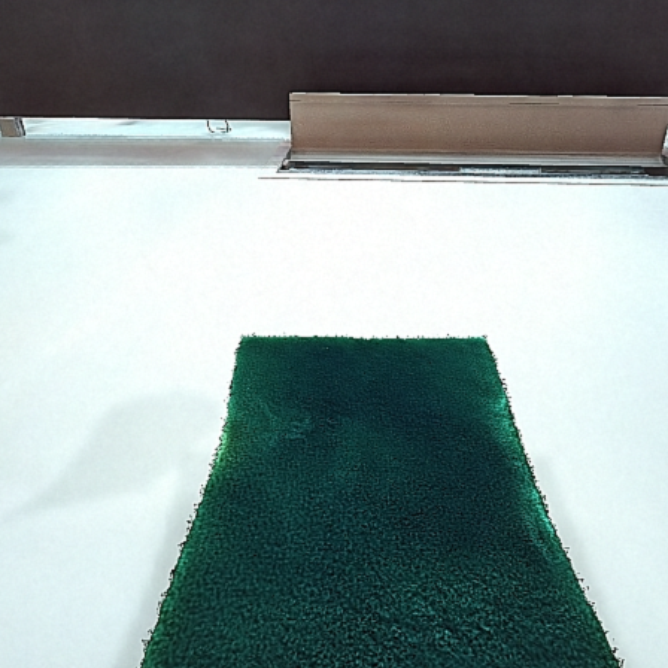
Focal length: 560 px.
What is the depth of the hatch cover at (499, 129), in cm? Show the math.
Physical size ≈ 36.9 cm
Edge pixels: (291, 127), (666, 132)
Apparent size = √((666 - 291)² + (132 - 127)²) = 375 px
Distance = focal length · physical size / apparent size = 560 · 36.9 / 375 = 55.1 cm
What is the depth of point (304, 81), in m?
0.57
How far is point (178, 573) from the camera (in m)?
0.09
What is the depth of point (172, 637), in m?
0.08
